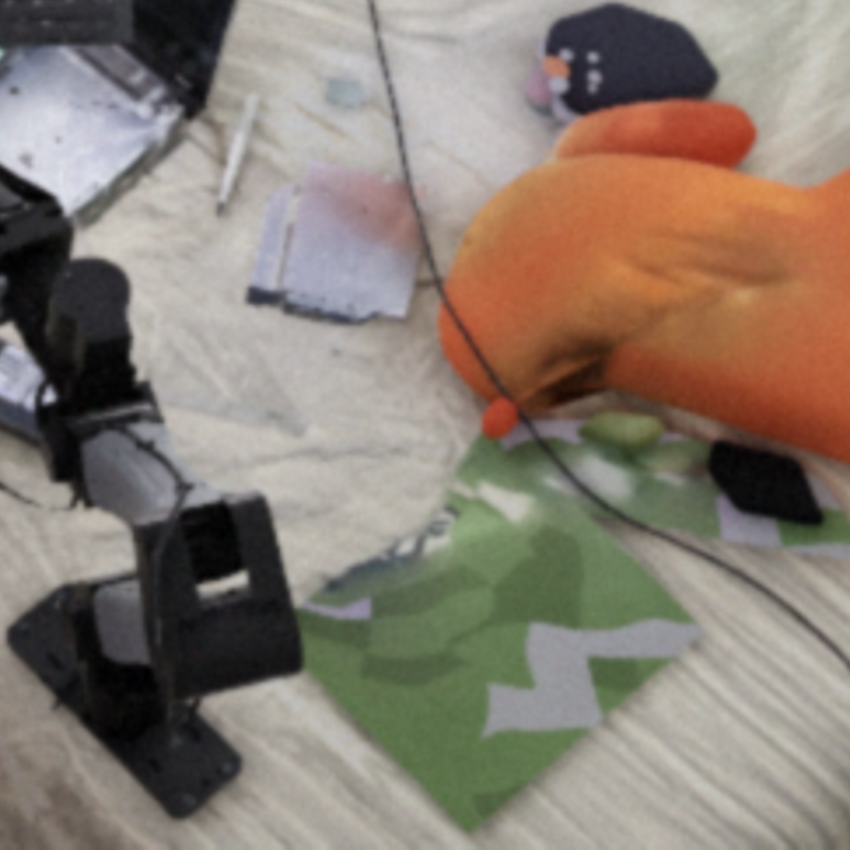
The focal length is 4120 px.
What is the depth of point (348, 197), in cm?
335.3
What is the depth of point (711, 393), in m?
3.237
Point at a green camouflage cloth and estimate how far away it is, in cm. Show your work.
Position in the image: (522, 676)
Edge pixels: (400, 539), (584, 734)
Span in the image = sqrt((584 - 400)^2 + (734 - 539)^2) = 268 px
True span: about 20.9 cm
Depth = focal length * true span / span in the image = 4120 * 20.9 / 268 = 321.3 cm
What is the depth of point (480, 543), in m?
3.198
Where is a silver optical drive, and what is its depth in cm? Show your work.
Position in the image: (358, 250)
Edge pixels: (262, 229), (419, 262)
Span in the image = sqrt((419 - 262)^2 + (262 - 229)^2) = 160 px
True span: about 12.9 cm
Depth = focal length * true span / span in the image = 4120 * 12.9 / 160 = 332.2 cm
